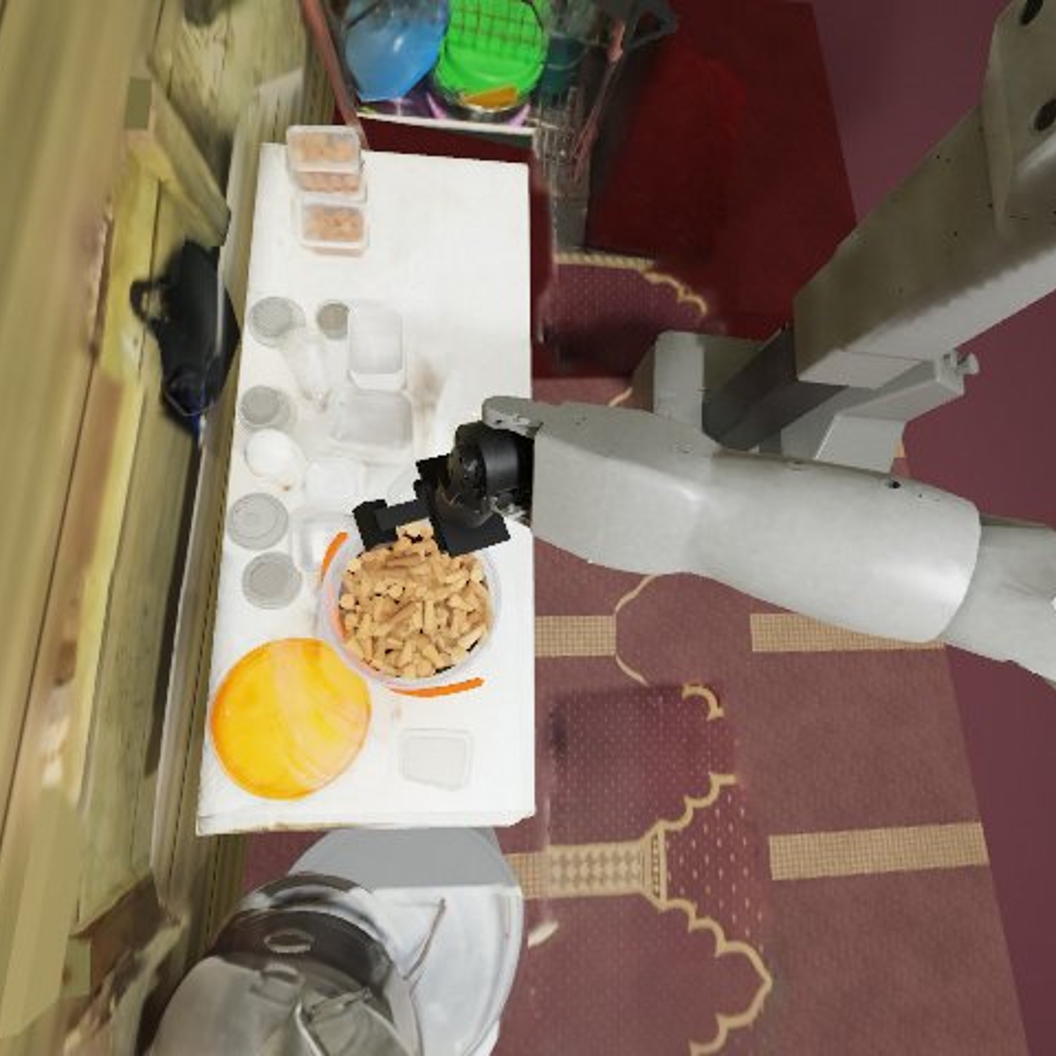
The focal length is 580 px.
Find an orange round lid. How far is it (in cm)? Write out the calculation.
Position in the image: (284, 705)
Edge pixels: (232, 664), (343, 775)
Size in the image = √((343 − 232)² + (775 − 664)²) = 157 px
Real size ≈ 21.1 cm
Distance from the camera = focal length × real size / size in the image = 580 × 21.1 / 157 = 77.9 cm
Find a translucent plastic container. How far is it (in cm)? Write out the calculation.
Position in the image: (344, 489)
Edge pixels: (305, 484), (360, 484)
Size in the image = 360 − 305 = 55 px
Real size ≈ 7.3 cm
Distance from the camera = focal length × real size / size in the image = 580 × 7.3 / 55 = 77.0 cm
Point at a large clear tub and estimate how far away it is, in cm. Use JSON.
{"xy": [337, 630], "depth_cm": 68.1}
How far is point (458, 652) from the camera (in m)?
0.68
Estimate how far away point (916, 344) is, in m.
0.86
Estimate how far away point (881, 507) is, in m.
0.35
